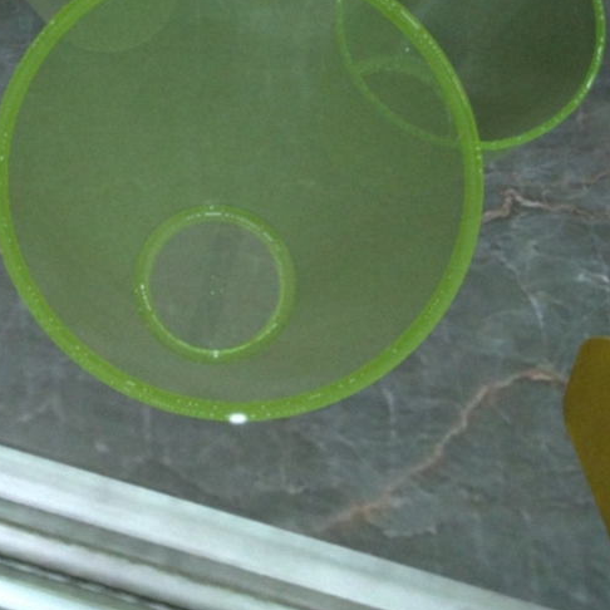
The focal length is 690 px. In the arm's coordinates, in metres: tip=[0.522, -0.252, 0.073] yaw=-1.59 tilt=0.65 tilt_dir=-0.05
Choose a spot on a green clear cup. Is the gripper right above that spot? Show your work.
Green clear cup: pixel (216, 117)
Going straight down, the gripper lands at: (213, 380)
Error right in the image ≈ 0.002 m
Error up in the image ≈ 0.070 m
Image right, in the arm's axes = (cos(yaw), sin(yaw)) = (cos(-1.59), sin(-1.59)) = (-0.019, -1.000)
Image up, in the arm's axes = (-sin(yaw), cos(yaw)) = (1.000, -0.019)
Move = error right * image right + error up * image up = 0.002 * (-0.019, -1.000) + 0.070 * (1.000, -0.019) = (0.070, -0.003) m
New position = tip + move = (0.522, -0.252) + (0.070, -0.003) = (0.592, -0.255) m
Length of the move = sqrt(0.070^2 + (-0.003)^2) = 0.070 m
Lined up (within 0.02 m)? 0.070 >= 0.02, so no
